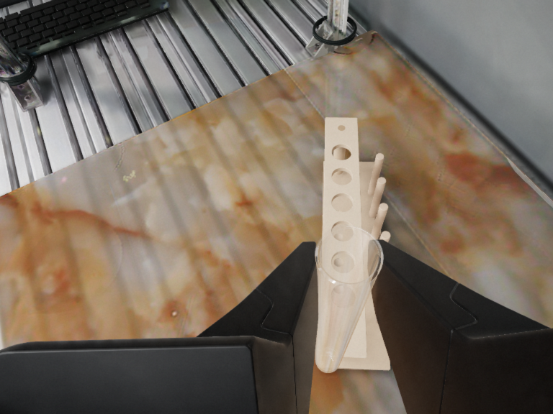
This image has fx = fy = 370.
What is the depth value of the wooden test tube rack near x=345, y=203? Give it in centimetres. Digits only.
42.3
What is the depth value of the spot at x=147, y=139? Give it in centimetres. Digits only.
50.8
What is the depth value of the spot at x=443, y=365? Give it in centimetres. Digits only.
6.0
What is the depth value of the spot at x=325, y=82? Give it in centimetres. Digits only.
53.3
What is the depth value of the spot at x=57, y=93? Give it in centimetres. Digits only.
58.6
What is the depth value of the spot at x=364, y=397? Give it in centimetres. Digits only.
33.2
